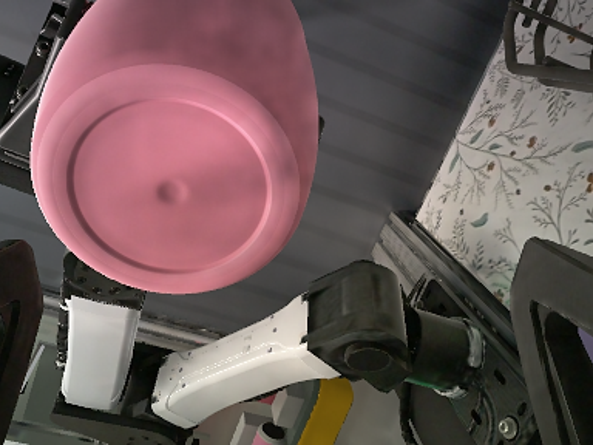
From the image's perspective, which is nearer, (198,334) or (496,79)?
(496,79)

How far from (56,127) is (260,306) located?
694 mm

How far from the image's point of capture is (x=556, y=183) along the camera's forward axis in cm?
46.4

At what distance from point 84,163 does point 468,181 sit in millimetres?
540

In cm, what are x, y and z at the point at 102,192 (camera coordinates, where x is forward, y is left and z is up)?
(11.2, 4.1, 0.6)

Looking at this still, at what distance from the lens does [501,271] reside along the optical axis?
1.631ft

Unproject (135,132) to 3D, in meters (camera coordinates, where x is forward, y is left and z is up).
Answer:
(0.106, 0.032, 0.018)

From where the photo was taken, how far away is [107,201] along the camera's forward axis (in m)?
0.114

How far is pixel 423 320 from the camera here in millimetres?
447

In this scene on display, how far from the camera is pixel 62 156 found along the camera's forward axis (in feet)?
0.348

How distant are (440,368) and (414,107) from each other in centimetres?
39.2

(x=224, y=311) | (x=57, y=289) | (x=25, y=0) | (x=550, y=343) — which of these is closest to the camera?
(x=550, y=343)

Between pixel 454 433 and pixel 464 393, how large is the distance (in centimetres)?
4.2

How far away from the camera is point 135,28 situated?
10.6 cm

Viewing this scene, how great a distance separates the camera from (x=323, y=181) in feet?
2.415

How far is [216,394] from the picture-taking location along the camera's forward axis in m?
0.495

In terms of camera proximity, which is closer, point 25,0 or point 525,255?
point 525,255
